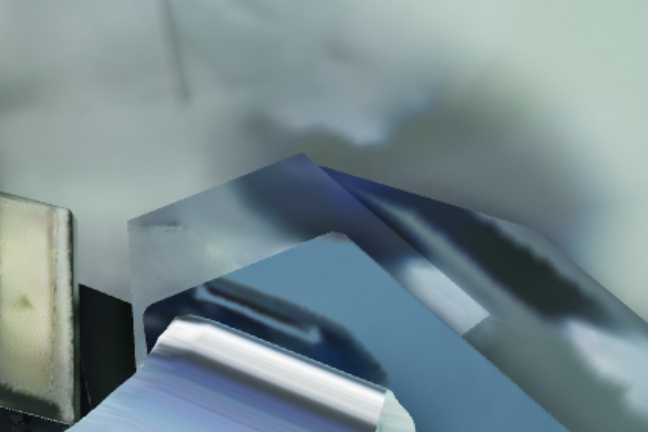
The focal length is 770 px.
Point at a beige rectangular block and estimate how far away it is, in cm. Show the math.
Pixel: (40, 380)
Edges: (34, 199), (34, 415)
Size in pixels = 415 − 199 = 216 px
Real size ≈ 7.2 cm
Distance from the camera = focal length × real size ÷ size in pixels = 770 × 7.2 ÷ 216 = 25.7 cm
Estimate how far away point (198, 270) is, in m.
0.26
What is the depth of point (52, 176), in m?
0.32
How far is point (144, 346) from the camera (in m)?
0.25
